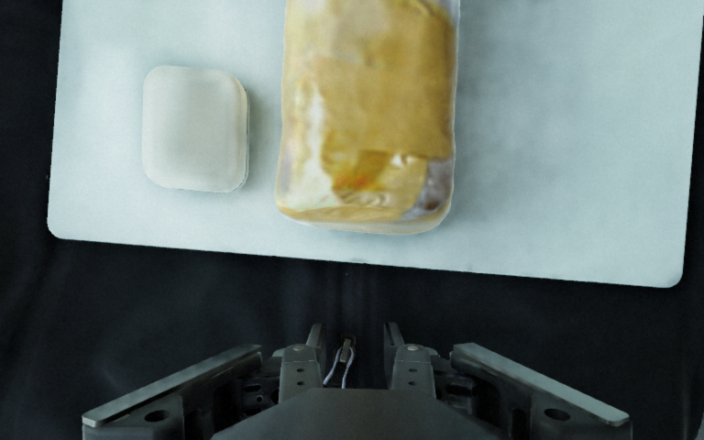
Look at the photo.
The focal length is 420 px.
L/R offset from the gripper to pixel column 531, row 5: right: 83 mm
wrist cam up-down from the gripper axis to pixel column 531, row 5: up: 160 mm
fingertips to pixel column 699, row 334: 170 mm
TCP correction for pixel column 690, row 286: right: 165 mm, then up: 26 mm
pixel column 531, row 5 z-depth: 197 mm
